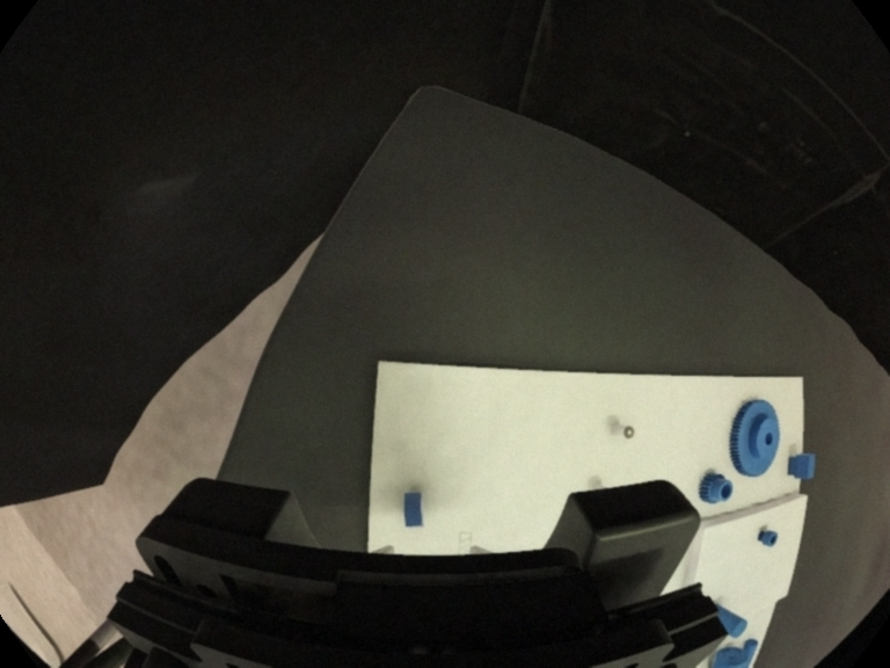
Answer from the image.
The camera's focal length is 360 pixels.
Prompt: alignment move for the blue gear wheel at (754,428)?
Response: 9.6 inches right, 0.3 inches up

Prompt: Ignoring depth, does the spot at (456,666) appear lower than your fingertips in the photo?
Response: yes

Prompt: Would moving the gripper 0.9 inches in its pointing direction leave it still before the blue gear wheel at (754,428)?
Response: yes

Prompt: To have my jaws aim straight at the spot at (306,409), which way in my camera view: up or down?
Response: up

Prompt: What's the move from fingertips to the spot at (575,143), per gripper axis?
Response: 4.7 inches right, 8.4 inches up, 7.2 inches forward

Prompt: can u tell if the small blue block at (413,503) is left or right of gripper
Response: left

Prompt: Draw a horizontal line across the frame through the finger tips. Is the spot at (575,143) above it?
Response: yes

